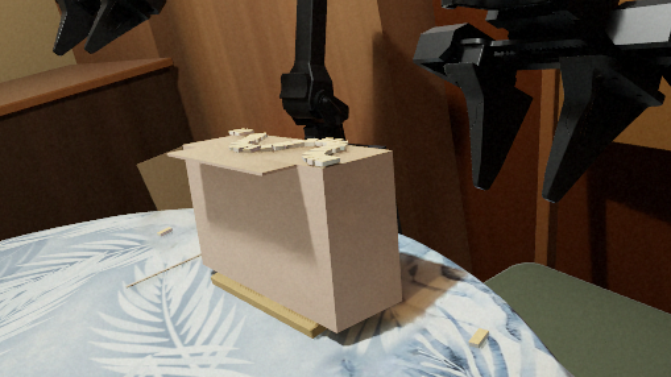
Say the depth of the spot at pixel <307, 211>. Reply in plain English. The depth at the spot at pixel <307, 211> is 0.525 meters.
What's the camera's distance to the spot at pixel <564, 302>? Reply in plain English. The distance from the camera to the spot at pixel <564, 302> is 1.019 meters.
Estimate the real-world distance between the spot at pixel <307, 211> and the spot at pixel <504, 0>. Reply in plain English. The distance of the spot at pixel <307, 211> from the spot at pixel <504, 0> is about 0.265 meters.
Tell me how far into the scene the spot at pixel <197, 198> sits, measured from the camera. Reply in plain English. Judging by eye, the spot at pixel <197, 198> is 0.687 meters from the camera.
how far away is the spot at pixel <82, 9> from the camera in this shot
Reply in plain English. The camera sees the spot at pixel <82, 9> at a depth of 0.789 meters.
